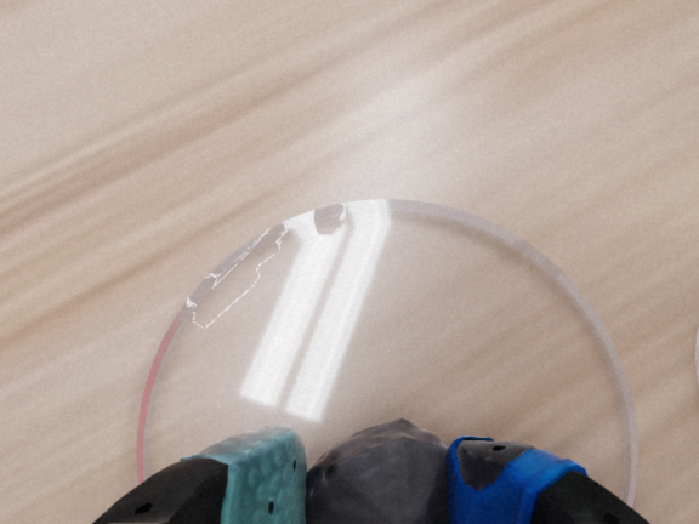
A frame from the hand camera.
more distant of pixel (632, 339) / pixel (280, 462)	pixel (632, 339)
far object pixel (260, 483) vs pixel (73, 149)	pixel (73, 149)
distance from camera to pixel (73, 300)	15 cm
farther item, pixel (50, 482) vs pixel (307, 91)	pixel (307, 91)
